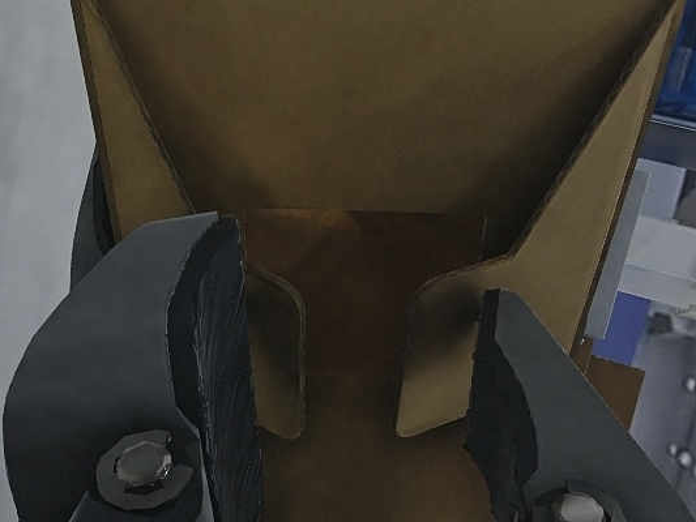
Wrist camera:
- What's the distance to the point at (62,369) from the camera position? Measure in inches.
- ~3.3 inches.
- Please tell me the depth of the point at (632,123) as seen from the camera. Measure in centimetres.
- ~12.1 centimetres.
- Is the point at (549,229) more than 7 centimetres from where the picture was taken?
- Yes.
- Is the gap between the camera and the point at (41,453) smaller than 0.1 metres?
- Yes.
